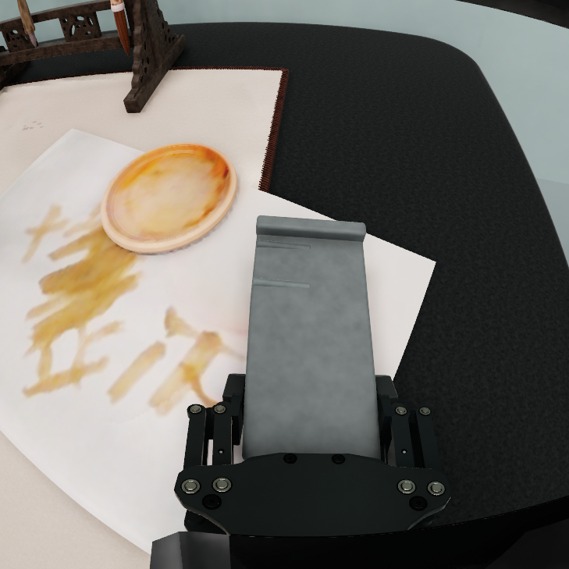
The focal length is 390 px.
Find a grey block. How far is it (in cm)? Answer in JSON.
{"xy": [315, 279], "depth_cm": 19.1}
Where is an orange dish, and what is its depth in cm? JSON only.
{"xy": [168, 193], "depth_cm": 27.3}
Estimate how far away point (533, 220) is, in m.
0.28
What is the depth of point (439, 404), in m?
0.20
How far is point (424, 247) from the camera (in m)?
0.26
